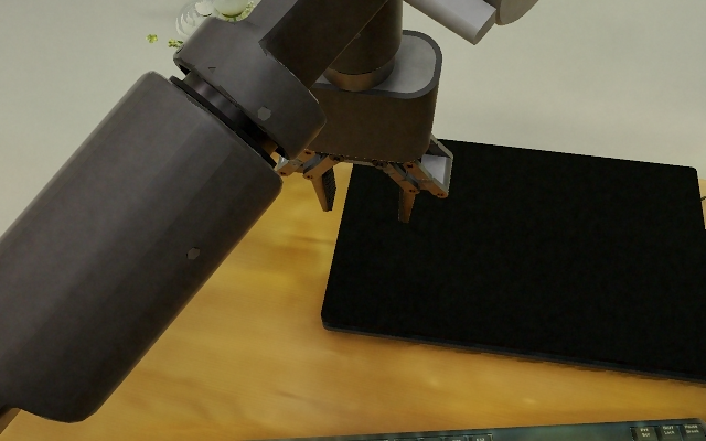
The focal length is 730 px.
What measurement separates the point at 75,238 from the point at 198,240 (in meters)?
0.035

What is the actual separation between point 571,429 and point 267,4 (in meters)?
0.455

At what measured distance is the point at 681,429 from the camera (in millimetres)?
569

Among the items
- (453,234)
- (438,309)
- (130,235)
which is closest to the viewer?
(130,235)

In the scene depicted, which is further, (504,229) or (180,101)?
(504,229)

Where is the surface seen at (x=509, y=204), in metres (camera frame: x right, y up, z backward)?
(0.149, 0.015, -0.699)

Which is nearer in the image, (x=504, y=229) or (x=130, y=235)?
(x=130, y=235)

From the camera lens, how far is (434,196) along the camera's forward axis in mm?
706

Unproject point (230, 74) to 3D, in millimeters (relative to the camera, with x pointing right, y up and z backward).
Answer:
(-37, 44, -220)

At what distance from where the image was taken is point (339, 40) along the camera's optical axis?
0.852 feet

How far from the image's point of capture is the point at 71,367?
8.48 inches

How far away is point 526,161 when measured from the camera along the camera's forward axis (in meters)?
0.731

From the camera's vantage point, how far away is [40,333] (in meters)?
0.210

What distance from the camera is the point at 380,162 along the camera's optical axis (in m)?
0.471

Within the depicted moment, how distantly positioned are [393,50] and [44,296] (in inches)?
8.58

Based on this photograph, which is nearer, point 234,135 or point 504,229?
point 234,135

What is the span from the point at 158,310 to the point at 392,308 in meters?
0.422

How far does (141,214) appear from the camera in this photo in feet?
0.700

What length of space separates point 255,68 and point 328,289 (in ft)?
1.441

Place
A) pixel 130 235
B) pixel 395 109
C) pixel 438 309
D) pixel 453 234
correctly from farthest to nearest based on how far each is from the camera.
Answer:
1. pixel 453 234
2. pixel 438 309
3. pixel 395 109
4. pixel 130 235

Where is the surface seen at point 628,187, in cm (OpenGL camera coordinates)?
(26.6, 3.1, -70.9)

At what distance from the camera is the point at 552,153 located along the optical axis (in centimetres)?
73.6
